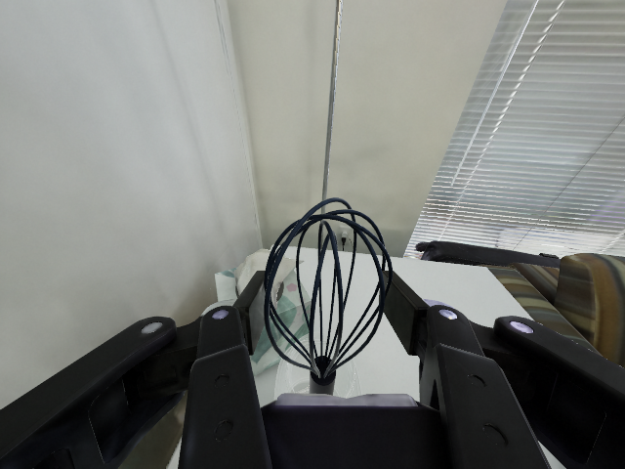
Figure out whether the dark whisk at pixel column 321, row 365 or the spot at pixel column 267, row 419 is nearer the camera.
The spot at pixel column 267, row 419
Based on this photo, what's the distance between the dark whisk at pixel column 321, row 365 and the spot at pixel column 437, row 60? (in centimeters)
86.3 centimeters
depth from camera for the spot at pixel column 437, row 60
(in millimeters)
590 millimeters
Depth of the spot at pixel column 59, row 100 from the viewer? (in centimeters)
25.3 centimeters
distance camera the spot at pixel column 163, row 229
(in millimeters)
433 millimeters
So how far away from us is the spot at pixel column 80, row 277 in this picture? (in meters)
0.294 meters
